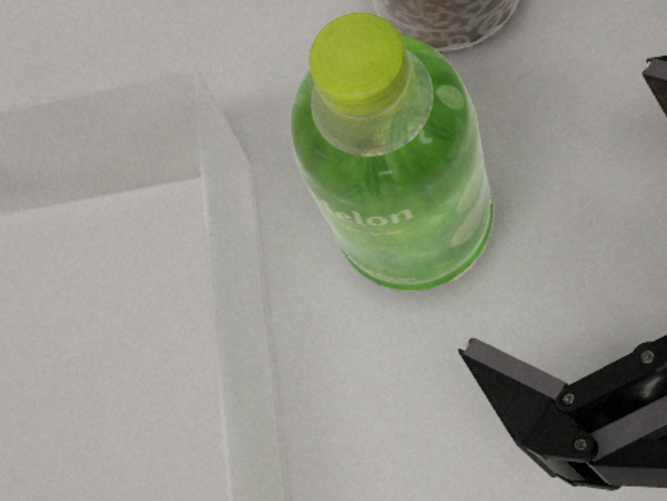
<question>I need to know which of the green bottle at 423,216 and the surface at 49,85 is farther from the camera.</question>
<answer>The surface at 49,85</answer>
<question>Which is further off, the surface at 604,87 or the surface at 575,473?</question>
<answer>The surface at 604,87</answer>
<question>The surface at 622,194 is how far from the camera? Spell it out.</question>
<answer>Fifty-two centimetres</answer>
